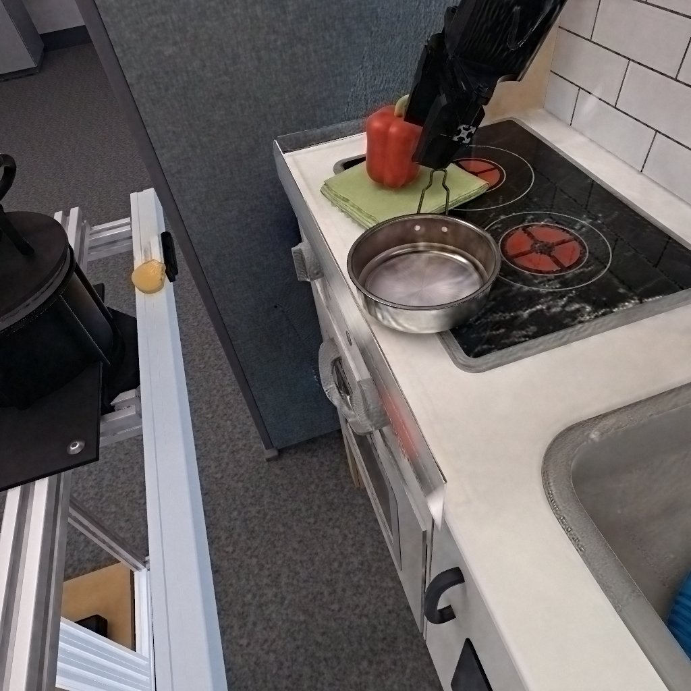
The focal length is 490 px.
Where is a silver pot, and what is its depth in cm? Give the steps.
Location: (449, 267)
Opposite edges: (371, 317), (474, 223)
Apparent span = √((474 − 371)² + (317 − 223)²) = 139 px
Physical span ≈ 9.7 cm
Distance from the camera = focal length × physical span ÷ apparent span = 490 × 9.7 ÷ 139 = 34.2 cm
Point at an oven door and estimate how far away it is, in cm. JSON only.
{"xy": [385, 474], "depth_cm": 44.3}
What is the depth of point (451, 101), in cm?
28.0
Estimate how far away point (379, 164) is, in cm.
40.1
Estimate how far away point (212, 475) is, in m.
1.034
